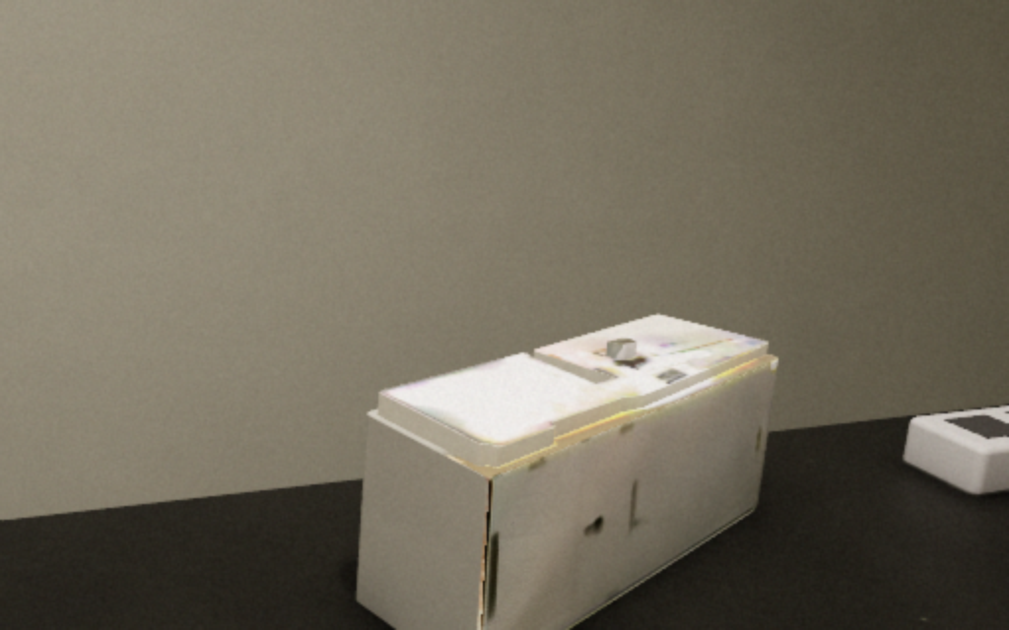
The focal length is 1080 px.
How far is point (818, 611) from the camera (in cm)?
45.8
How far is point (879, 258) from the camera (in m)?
2.068
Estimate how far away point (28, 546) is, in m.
0.454
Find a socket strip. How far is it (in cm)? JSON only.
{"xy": [939, 441], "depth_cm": 61.3}
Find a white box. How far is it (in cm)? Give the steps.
Location: (625, 453)
Edges: (533, 356), (602, 607)
Span in the image = √((602 − 533)² + (607 − 356)²) = 260 px
Actual span ≈ 10.9 cm
Distance = focal length × actual span ÷ span in the image = 1080 × 10.9 ÷ 260 = 45.3 cm
